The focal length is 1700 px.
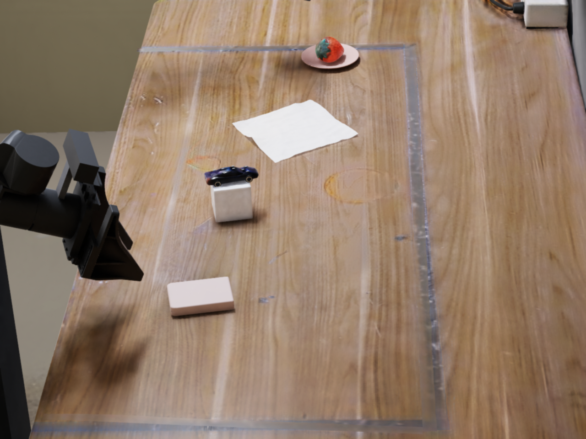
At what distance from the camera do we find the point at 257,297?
225.4cm

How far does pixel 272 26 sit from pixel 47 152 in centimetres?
98.8

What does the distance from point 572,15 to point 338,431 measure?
3.968 feet

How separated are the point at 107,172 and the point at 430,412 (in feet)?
2.47

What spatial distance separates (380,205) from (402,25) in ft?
2.01

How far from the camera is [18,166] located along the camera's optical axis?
6.702ft

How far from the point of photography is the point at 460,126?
2.64m

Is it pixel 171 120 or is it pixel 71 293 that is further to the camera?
pixel 171 120

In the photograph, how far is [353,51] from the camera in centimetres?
286.5

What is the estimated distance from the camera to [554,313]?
7.200 ft

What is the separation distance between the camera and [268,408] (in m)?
2.05

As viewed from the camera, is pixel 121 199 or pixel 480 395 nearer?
pixel 480 395

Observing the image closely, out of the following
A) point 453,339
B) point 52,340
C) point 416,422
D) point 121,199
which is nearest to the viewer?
point 416,422

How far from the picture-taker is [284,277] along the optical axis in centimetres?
229.2

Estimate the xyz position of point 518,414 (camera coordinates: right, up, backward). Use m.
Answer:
(0.268, -0.232, -2.017)

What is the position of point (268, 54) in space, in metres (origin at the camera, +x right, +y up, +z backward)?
(-0.042, 0.281, -2.887)

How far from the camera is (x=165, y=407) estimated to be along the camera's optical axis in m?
2.06
